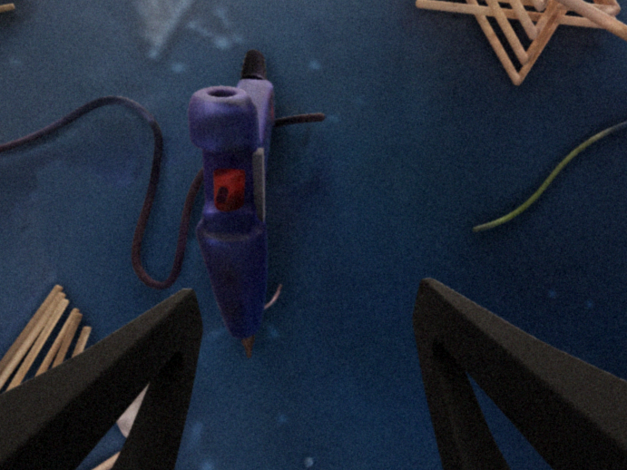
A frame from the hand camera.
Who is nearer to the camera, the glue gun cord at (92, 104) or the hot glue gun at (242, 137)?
The hot glue gun
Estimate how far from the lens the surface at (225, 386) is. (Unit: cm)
Roughly 18.5 cm
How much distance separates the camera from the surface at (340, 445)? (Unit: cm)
Roughly 18.3 cm
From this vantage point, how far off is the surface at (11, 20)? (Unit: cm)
Roughly 21.7 cm
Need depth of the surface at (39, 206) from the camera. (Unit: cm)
Roughly 19.8 cm
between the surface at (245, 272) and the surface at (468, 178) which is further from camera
The surface at (468, 178)
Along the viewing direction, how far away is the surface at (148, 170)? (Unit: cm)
Roughly 20.4 cm
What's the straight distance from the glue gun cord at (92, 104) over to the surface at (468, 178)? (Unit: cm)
Roughly 22.2 cm
